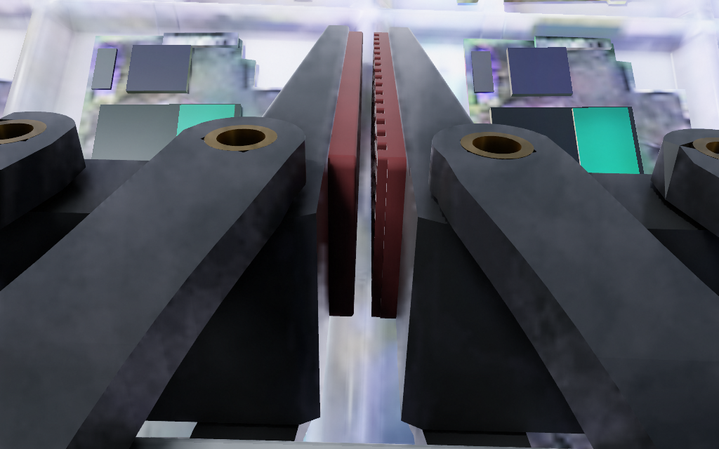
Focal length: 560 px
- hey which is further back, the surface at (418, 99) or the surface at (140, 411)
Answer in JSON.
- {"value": "surface at (418, 99)"}
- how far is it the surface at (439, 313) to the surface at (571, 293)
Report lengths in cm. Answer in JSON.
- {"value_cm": 2.1}
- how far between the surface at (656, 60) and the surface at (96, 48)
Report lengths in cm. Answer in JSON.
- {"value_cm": 13.6}
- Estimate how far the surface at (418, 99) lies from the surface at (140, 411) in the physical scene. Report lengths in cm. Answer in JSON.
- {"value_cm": 5.7}
